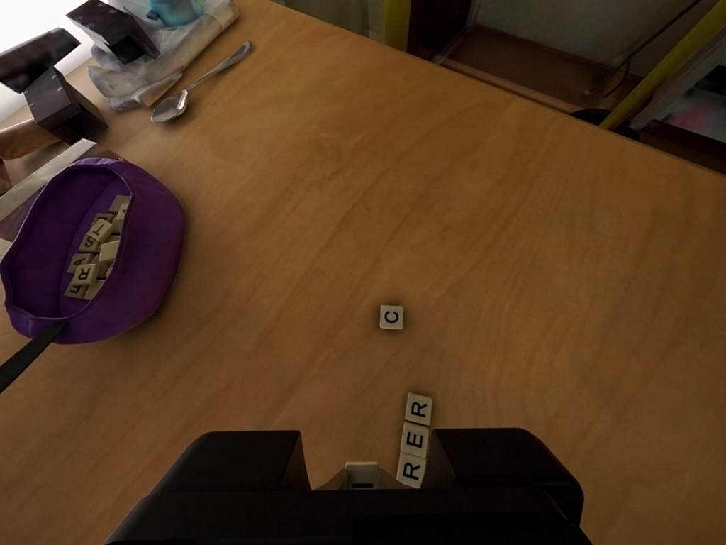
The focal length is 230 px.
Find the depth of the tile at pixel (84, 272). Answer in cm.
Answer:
20.5
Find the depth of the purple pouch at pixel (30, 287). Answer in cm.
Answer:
19.9
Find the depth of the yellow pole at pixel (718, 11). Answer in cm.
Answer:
67.7
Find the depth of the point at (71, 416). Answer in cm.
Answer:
19.9
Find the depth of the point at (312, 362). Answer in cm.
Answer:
19.6
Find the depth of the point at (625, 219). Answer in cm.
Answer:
21.2
